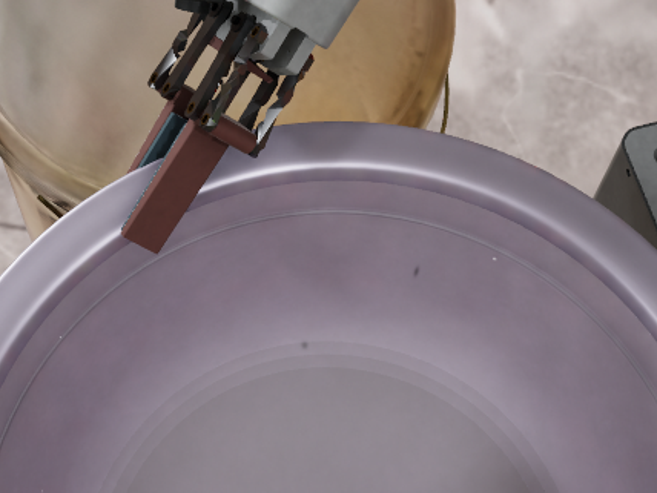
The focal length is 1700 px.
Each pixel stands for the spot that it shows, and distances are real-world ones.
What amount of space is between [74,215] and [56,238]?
0.014 meters

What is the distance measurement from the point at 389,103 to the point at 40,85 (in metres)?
0.205

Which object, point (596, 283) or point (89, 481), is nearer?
point (596, 283)

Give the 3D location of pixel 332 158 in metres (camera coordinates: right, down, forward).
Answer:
(0.002, -0.042, 0.817)

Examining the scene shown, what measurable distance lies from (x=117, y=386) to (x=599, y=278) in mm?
259

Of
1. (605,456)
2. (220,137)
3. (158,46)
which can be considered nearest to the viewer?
(220,137)

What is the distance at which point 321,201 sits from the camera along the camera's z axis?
33.28 inches

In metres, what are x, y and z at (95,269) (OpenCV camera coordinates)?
(-0.110, 0.011, 0.801)

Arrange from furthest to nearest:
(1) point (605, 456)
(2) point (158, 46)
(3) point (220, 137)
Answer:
(2) point (158, 46), (1) point (605, 456), (3) point (220, 137)

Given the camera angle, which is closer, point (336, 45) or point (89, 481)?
point (89, 481)

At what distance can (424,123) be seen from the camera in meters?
1.001

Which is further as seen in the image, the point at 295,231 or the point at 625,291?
the point at 295,231

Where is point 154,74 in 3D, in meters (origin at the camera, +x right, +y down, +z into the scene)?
(-0.085, -0.084, 0.827)

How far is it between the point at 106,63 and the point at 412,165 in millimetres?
259

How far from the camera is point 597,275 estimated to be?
813 millimetres

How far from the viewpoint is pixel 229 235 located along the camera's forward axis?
0.852 m

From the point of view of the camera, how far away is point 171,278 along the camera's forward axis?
2.830ft

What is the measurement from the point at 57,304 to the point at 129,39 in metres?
0.263

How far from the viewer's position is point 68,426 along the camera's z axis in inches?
34.36

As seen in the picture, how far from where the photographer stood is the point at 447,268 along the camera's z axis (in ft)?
2.898

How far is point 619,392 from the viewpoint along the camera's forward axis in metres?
0.859

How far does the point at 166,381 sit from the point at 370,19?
0.263 meters

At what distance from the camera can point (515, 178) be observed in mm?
819
